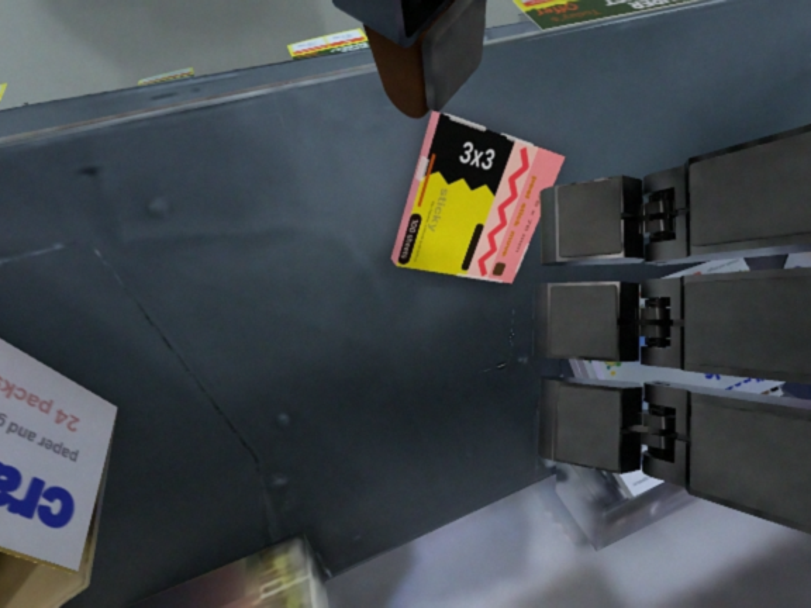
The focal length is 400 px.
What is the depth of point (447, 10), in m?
0.094
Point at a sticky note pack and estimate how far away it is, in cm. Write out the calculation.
Location: (451, 209)
Edge pixels: (458, 275), (498, 133)
Apparent span = √((498 − 458)² + (275 − 133)²) = 148 px
Real span ≈ 7.8 cm
Distance from the camera = focal length × real span ÷ apparent span = 400 × 7.8 ÷ 148 = 21.1 cm
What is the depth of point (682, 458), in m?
0.130
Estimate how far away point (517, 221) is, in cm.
23.1
